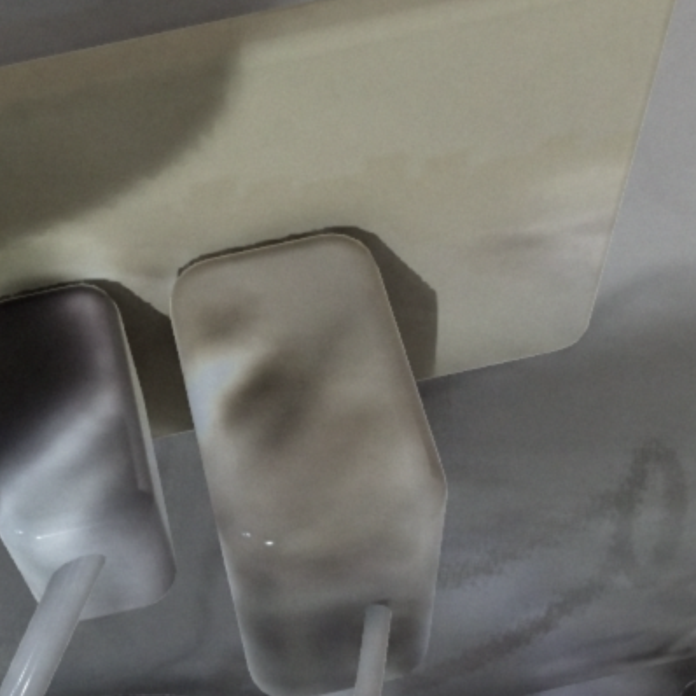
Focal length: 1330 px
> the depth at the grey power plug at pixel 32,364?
Roughly 15.1 cm.
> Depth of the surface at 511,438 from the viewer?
Roughly 23.5 cm.
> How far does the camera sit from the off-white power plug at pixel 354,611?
Roughly 15.8 cm.
